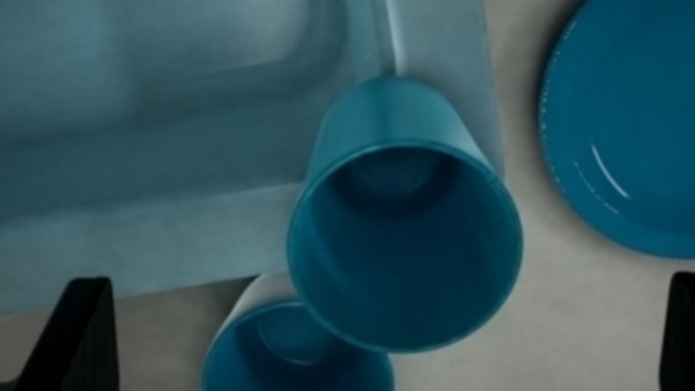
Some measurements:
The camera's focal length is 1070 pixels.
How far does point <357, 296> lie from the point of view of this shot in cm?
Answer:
20.5
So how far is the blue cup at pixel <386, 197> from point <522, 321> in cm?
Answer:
12.8
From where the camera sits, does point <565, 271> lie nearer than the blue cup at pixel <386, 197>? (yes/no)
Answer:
no
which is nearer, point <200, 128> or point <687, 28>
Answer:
point <200, 128>
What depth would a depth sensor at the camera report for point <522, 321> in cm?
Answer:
35.1
